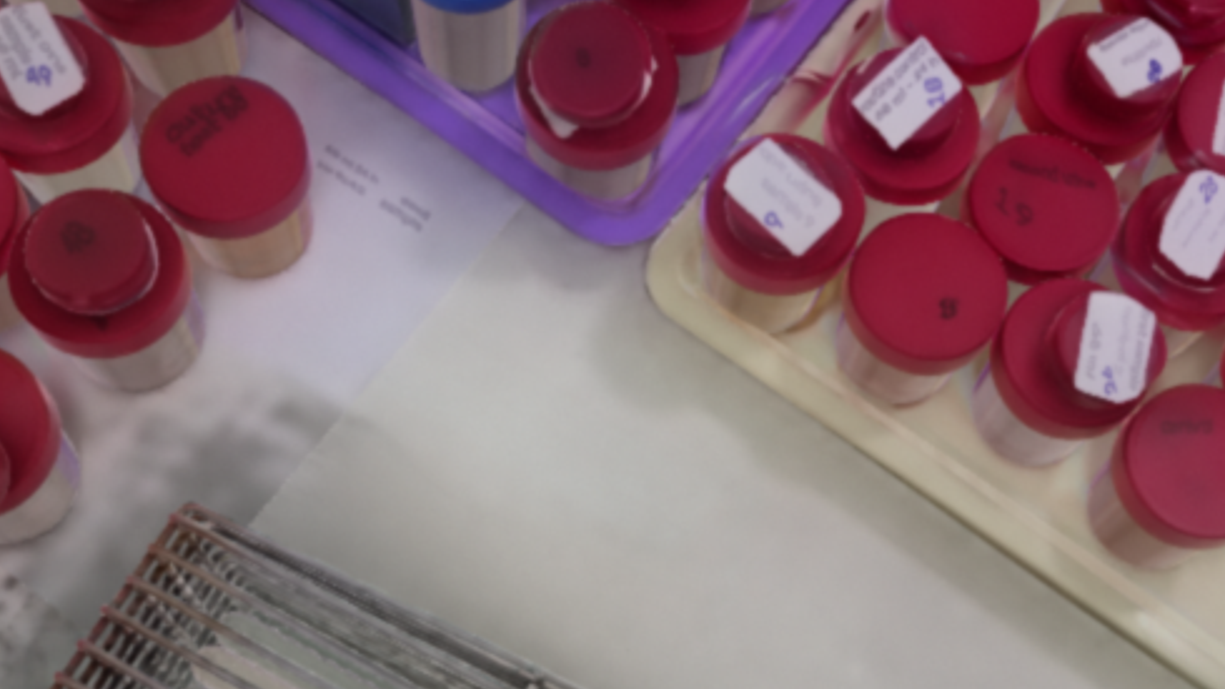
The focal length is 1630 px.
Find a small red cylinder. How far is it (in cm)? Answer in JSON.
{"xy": [579, 71], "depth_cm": 53.7}
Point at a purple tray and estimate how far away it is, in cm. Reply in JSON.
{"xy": [732, 111], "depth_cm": 60.0}
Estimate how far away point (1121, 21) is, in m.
0.569
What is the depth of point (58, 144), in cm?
53.1
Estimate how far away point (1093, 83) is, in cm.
56.0
